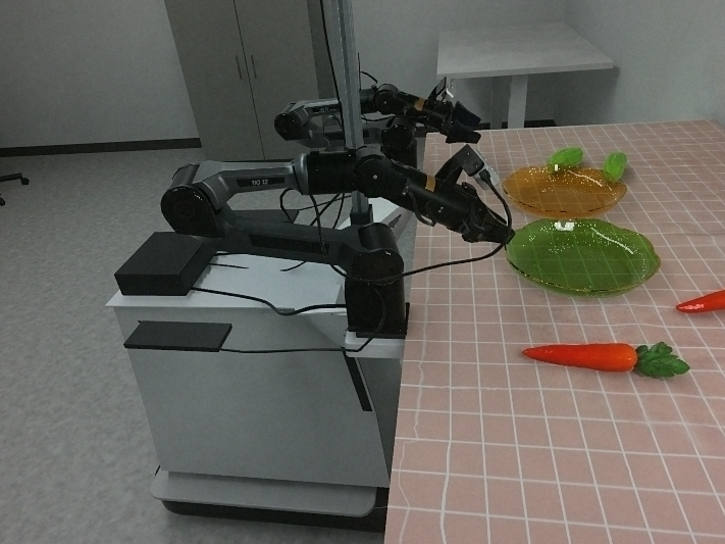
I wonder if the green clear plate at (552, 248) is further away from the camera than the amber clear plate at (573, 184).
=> No.
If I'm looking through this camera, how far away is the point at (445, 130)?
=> 1.20 m.
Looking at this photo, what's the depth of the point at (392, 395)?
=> 1.39 m.
